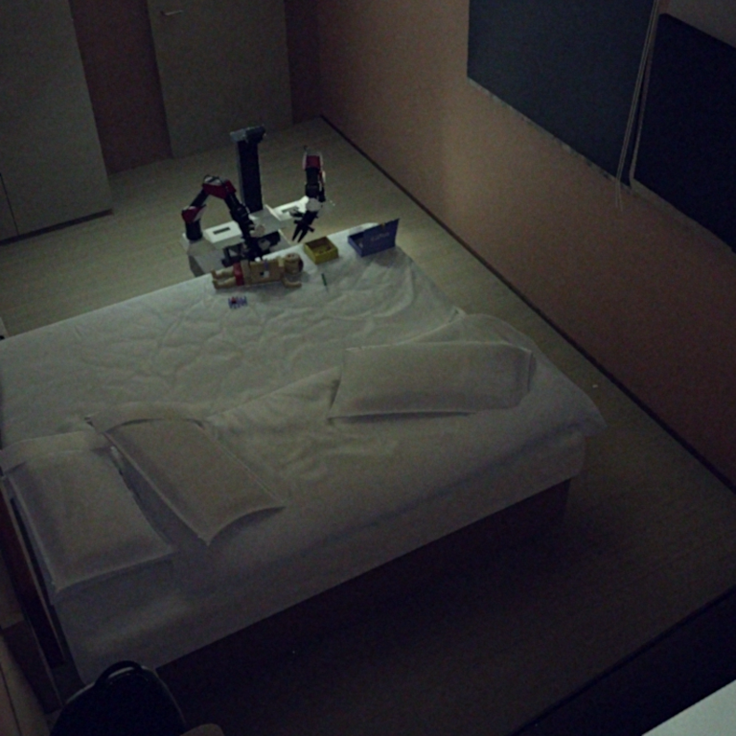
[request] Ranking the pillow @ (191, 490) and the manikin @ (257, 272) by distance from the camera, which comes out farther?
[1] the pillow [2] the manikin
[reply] 2
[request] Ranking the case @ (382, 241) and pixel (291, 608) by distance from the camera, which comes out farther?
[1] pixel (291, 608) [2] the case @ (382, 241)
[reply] 2
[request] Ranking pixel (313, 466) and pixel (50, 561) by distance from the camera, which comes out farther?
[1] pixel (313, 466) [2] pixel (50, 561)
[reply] 1
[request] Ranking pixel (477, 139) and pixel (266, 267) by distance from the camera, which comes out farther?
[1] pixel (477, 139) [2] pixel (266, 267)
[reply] 1
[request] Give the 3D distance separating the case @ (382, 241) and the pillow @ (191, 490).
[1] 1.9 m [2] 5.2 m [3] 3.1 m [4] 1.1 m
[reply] 1
